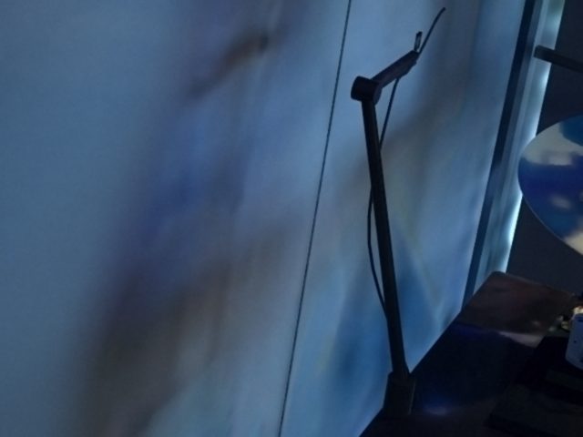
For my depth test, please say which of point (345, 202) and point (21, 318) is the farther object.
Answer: point (345, 202)
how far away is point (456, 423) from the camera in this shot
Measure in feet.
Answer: 10.3 feet
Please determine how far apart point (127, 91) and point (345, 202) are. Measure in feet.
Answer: 3.6 feet
